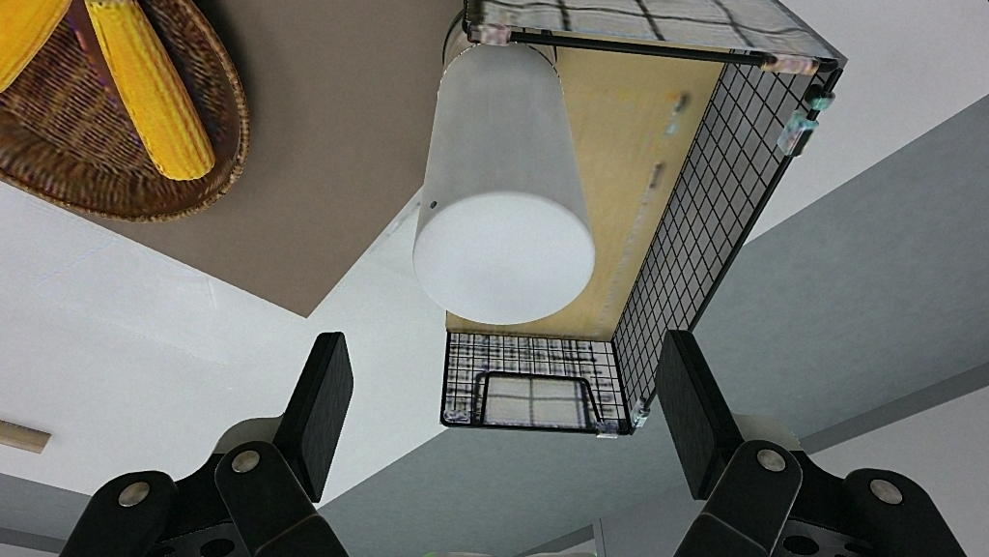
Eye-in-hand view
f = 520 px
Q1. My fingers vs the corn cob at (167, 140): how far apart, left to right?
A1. left 284 millimetres

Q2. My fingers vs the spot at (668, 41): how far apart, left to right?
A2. right 68 millimetres

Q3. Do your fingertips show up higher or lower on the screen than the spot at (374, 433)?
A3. higher

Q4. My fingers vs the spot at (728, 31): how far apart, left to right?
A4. right 99 millimetres

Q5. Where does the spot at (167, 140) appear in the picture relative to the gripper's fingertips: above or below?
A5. above

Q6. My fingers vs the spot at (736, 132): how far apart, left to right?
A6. right 139 millimetres

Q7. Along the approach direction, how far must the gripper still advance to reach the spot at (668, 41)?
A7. approximately 109 millimetres

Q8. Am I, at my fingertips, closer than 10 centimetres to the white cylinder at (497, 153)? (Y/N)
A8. Y

